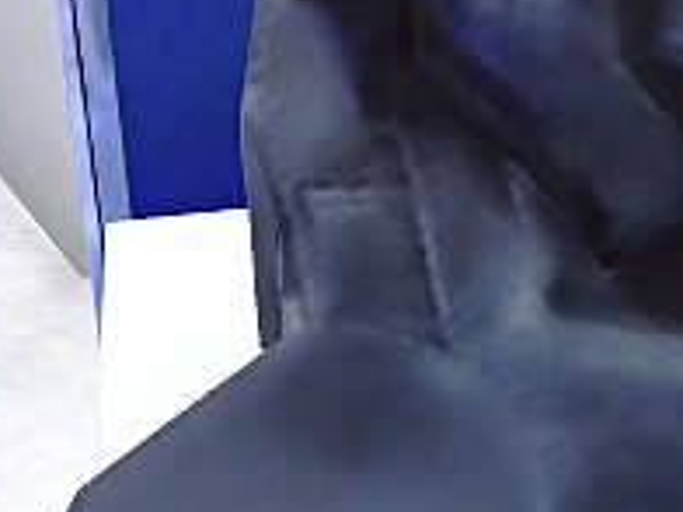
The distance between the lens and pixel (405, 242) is 43.1 centimetres.
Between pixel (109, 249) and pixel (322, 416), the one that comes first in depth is pixel (322, 416).
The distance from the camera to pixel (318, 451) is 44.2 centimetres.
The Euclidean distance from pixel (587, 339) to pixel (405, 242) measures 4.8 centimetres.
